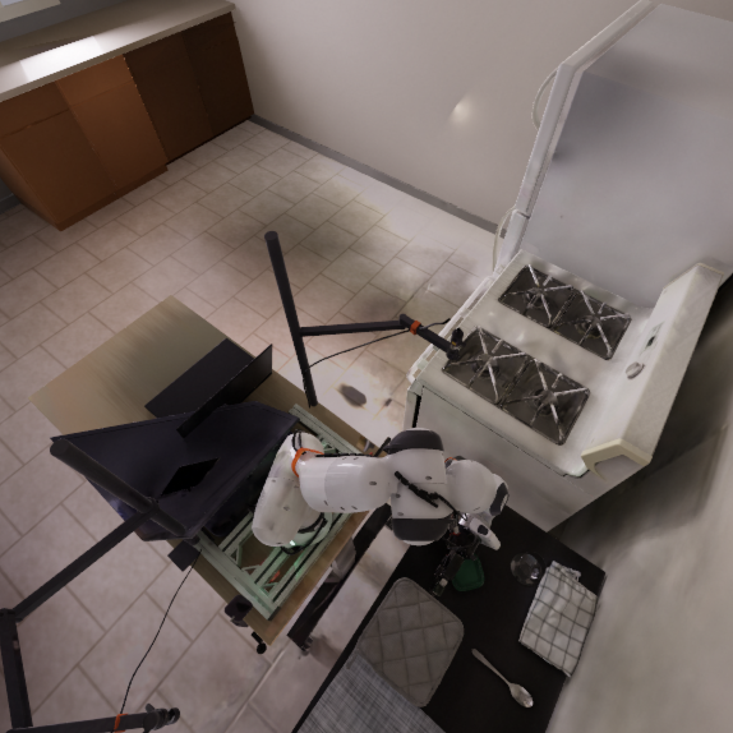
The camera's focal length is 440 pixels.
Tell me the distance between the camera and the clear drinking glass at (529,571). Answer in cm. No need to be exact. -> About 127 centimetres
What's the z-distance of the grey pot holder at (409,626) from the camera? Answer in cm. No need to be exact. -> About 111 centimetres
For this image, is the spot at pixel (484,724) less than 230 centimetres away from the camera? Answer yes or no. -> Yes
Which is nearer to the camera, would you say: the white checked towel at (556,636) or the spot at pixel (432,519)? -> The spot at pixel (432,519)
